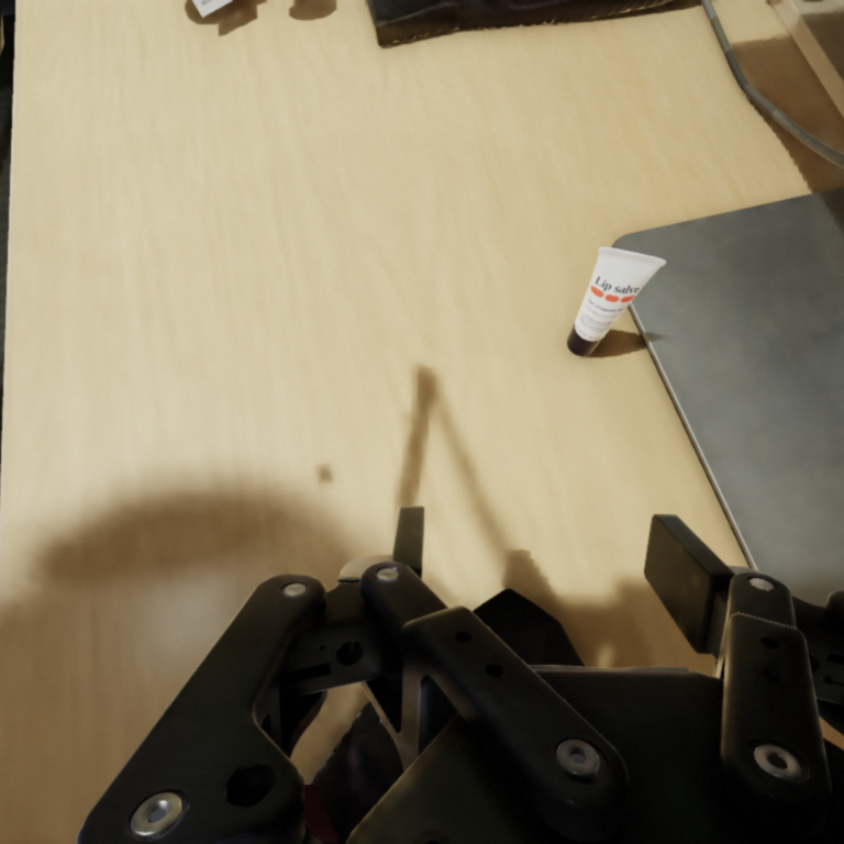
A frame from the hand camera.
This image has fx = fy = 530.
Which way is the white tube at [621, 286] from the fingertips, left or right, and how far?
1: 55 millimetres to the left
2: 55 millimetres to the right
2
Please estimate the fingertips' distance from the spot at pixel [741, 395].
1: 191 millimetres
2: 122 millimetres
1
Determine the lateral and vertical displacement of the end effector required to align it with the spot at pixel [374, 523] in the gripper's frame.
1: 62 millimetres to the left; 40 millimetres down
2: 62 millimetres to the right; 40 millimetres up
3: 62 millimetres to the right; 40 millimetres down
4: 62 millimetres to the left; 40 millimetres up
1
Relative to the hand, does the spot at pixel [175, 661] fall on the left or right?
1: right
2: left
2
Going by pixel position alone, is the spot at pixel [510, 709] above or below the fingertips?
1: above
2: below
2
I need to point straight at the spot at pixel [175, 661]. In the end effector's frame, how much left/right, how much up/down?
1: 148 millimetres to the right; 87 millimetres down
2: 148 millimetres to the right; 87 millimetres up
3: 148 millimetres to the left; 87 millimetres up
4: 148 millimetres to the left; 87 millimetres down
4
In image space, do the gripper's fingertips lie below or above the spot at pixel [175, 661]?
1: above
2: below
1
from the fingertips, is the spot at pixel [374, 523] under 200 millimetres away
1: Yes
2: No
1
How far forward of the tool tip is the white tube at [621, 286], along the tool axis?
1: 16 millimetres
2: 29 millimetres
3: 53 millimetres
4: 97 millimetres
4
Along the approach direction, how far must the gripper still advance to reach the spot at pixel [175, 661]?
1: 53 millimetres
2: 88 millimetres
1
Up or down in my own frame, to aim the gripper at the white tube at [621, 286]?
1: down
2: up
2
